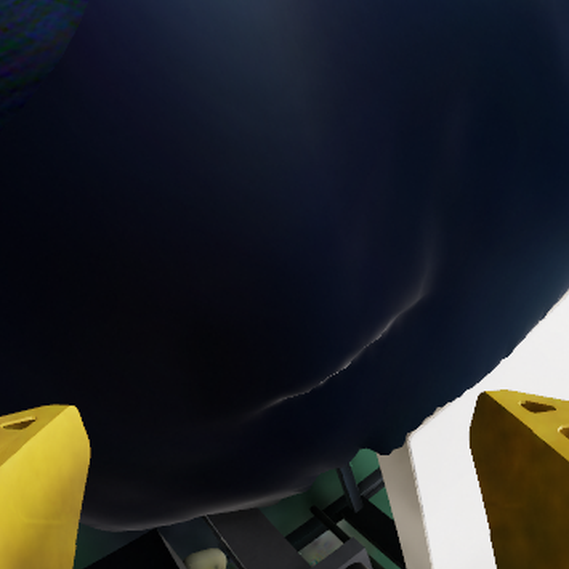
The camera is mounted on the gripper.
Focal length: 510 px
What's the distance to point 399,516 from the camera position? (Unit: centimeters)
34.1 cm

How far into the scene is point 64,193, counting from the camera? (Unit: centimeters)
16.7 cm

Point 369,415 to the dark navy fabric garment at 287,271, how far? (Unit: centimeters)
10.5 cm

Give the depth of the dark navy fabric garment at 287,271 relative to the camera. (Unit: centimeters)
18.4 cm

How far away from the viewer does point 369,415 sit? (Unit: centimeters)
25.0 cm

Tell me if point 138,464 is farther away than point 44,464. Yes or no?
Yes

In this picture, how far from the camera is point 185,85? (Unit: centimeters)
16.1 cm

